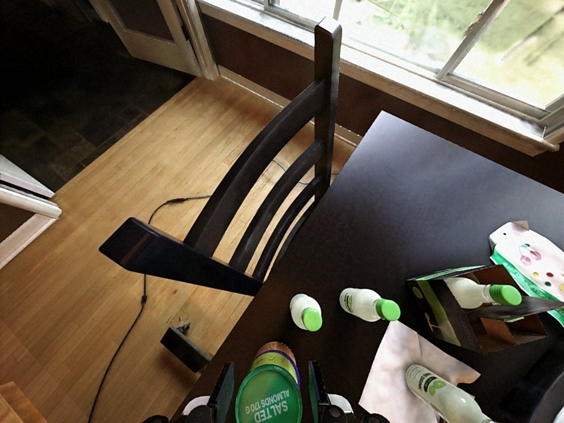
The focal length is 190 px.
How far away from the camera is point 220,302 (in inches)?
42.38

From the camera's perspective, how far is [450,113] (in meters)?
0.949

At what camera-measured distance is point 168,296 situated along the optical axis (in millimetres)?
1088

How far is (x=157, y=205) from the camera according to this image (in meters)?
1.290

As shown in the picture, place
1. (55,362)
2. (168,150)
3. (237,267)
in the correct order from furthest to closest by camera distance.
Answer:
1. (168,150)
2. (55,362)
3. (237,267)

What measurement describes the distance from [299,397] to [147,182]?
1542mm

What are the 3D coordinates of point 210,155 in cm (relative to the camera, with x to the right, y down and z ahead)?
(-54.2, -42.2, 143.6)

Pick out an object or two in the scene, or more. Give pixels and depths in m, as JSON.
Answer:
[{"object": "black chair", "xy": [193, 255], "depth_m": 0.211}, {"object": "bottle", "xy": [360, 302], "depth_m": 0.309}, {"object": "cable", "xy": [143, 301], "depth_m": 1.065}]

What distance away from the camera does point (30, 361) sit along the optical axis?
0.978 meters

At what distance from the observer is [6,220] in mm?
1073

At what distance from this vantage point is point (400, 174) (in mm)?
517

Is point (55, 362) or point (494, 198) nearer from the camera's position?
point (494, 198)

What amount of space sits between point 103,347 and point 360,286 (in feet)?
4.482

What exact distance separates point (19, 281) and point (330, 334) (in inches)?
70.80

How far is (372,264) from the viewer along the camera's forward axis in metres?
0.434

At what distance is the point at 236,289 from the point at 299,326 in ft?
0.415

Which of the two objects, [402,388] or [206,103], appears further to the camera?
[206,103]

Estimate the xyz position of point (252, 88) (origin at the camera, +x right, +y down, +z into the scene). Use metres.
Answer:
(-0.252, -1.054, 1.630)
